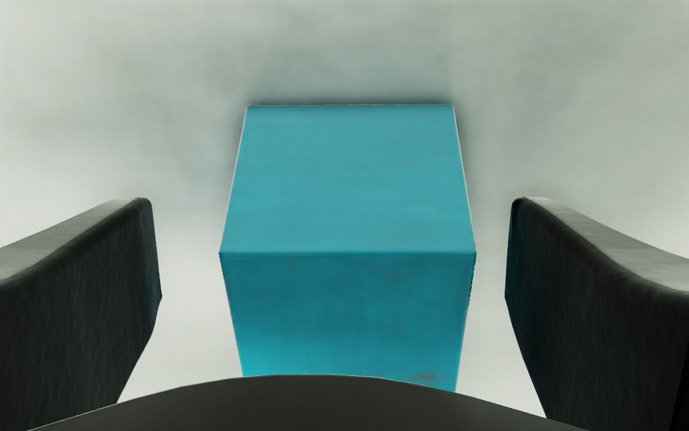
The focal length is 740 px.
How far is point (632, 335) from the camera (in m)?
0.082
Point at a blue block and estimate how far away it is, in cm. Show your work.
Position in the image: (386, 219)
Opposite edges: (222, 230), (476, 250)
Size in pixels = √((476 - 222)² + (250 - 230)²) = 255 px
Physical size ≈ 3.9 cm
Distance = focal length × physical size / size in pixels = 740 × 3.9 / 255 = 11.3 cm
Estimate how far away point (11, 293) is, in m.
0.082
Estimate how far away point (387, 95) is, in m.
0.139
